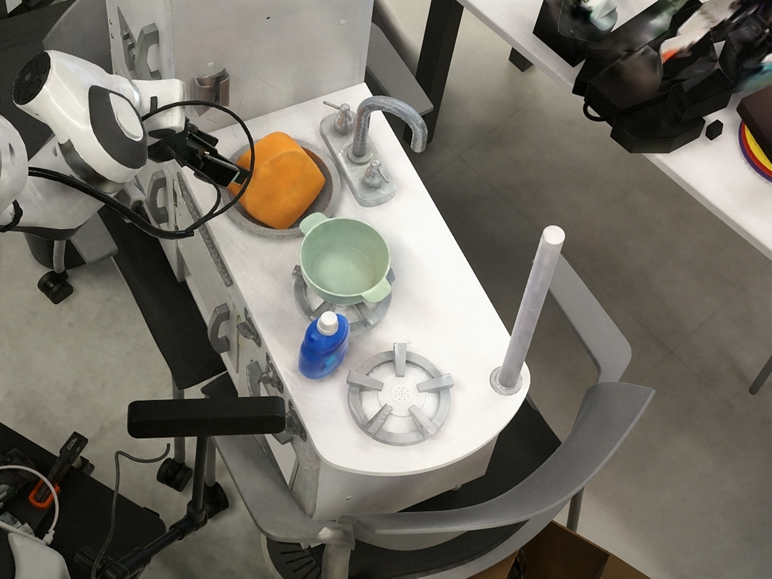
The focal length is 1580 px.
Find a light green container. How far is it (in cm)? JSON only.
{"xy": [345, 277], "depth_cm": 208.5}
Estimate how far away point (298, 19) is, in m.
2.096
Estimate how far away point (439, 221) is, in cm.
218.0
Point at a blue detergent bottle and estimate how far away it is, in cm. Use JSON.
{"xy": [324, 348], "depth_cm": 196.4}
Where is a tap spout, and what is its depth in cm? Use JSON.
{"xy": [367, 108], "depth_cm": 209.2}
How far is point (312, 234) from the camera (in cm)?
207.2
